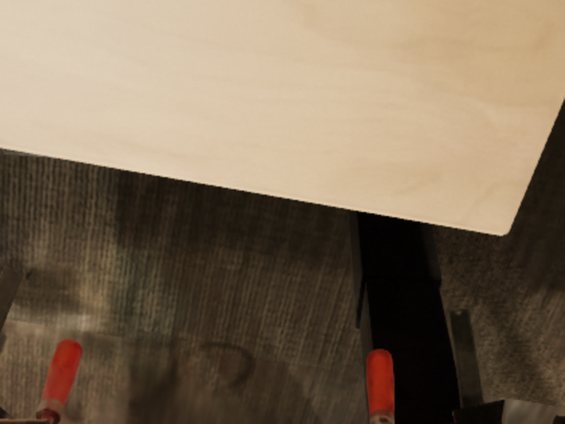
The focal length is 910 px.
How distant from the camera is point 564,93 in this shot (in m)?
0.384

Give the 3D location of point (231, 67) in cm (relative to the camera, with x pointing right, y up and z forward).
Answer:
(-2.1, 6.0, 38.1)

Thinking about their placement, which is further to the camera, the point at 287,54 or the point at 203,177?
the point at 203,177

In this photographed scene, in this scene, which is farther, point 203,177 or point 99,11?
point 203,177

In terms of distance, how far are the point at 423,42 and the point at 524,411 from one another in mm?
1302

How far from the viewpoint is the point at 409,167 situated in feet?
1.329

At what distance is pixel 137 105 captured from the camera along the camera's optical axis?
391mm

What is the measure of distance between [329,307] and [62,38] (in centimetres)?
109.7

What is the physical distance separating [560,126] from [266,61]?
3.143 feet

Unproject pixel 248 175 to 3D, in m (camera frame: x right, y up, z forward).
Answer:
(-0.015, 0.017, 0.409)

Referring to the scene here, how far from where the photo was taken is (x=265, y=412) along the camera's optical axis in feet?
5.140

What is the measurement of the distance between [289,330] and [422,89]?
43.59 inches

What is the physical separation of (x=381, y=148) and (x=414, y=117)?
0.020 metres

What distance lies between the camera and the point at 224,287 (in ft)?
4.649

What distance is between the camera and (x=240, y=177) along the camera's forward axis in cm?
41.0

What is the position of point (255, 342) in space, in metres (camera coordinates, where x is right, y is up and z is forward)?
(-0.044, -0.214, 1.479)

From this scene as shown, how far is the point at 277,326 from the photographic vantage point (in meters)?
1.459

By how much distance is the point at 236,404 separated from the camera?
1.557 metres

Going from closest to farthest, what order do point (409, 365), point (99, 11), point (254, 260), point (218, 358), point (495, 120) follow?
point (99, 11), point (495, 120), point (409, 365), point (254, 260), point (218, 358)

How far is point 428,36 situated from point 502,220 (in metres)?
0.099

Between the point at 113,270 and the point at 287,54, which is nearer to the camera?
the point at 287,54

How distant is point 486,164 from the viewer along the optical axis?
40.4 centimetres

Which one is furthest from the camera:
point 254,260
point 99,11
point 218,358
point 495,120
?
point 218,358
